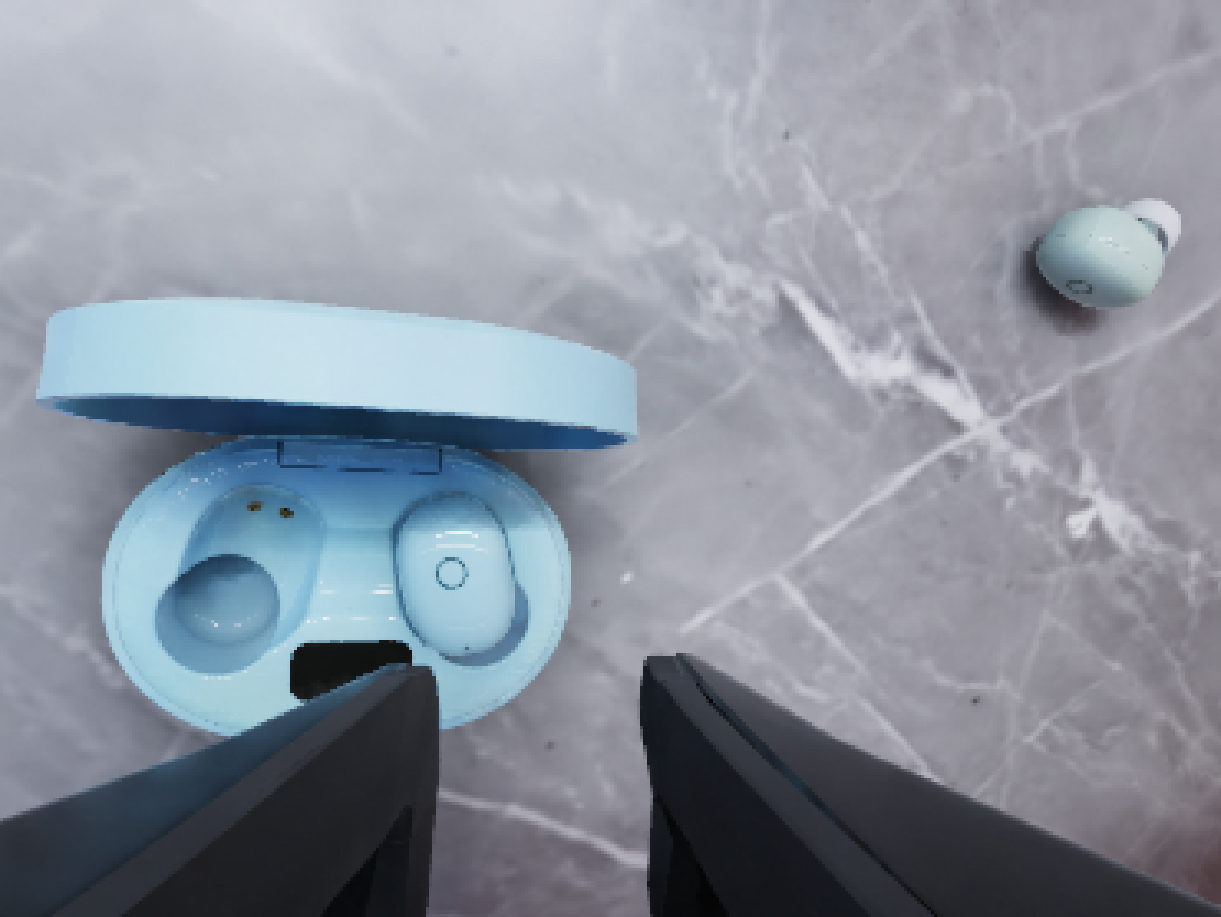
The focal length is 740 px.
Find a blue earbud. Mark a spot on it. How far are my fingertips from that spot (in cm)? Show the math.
Where the fingertips would meet: pixel (536, 724), depth ≈ 7.7 cm
Blue earbud: pixel (473, 582), depth ≈ 9.5 cm
Forward = object depth - fingertip depth = 9.5 - 7.7 = 1.8 cm
Right of the fingertips ≈ -0.9 cm
Down from the fingertips ≈ -1.2 cm
Distance = sqrt(forward^2 + right^2 + down^2) = sqrt(1.8^2 + (-0.9)^2 + (-1.2)^2) = 2.3 cm
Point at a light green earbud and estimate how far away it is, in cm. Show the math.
Position in the image: (1093, 268)
Edge pixels: (1056, 224), (1161, 270)
Size in pixels = sqrt((1161 - 1056)^2 + (270 - 224)^2) = 115 px
Actual size ≈ 1.9 cm
Depth = focal length * actual size / size in pixels = 740 * 1.9 / 115 = 12.2 cm
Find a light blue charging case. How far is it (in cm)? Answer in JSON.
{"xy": [288, 559], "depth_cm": 10.1}
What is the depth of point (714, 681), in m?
0.061
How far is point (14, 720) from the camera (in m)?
0.106
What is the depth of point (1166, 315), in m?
0.153
